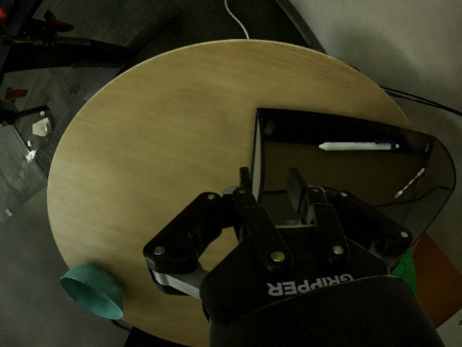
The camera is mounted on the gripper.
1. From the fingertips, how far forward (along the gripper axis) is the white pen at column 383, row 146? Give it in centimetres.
8.3 centimeters
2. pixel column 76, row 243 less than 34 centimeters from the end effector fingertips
nope
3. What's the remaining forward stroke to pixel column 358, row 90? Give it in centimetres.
9.6 centimeters
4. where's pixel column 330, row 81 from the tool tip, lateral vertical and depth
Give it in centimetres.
right: 9.4 centimeters, up: 8.4 centimeters and forward: 9.6 centimeters
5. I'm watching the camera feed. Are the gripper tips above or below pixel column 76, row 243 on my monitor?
above
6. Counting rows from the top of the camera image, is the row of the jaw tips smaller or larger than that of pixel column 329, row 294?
smaller
